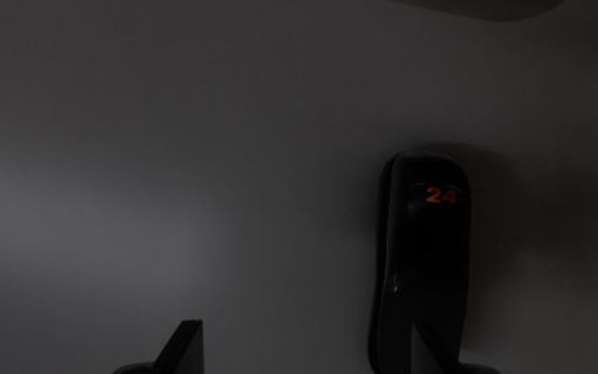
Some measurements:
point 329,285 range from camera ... 28.4 cm
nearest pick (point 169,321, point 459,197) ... point 459,197
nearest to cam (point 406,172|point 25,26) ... point 406,172
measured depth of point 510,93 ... 27.0 cm
